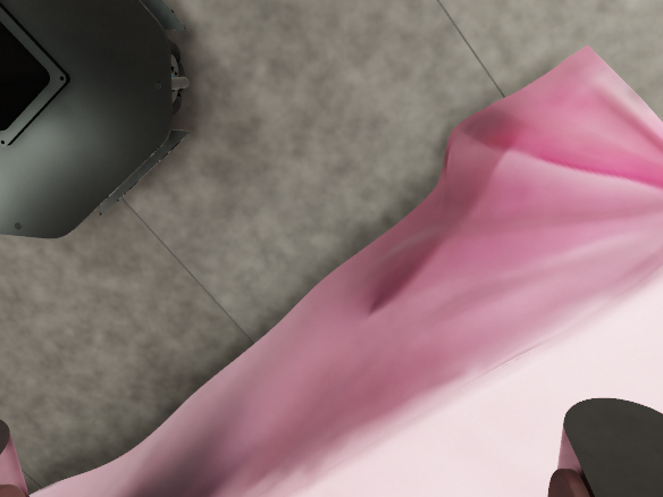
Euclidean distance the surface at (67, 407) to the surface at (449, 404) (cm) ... 131
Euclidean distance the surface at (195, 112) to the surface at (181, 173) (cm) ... 14
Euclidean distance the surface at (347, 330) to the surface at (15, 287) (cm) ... 100
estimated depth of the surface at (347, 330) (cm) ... 74
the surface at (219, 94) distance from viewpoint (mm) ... 1125
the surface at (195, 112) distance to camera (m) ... 1.14
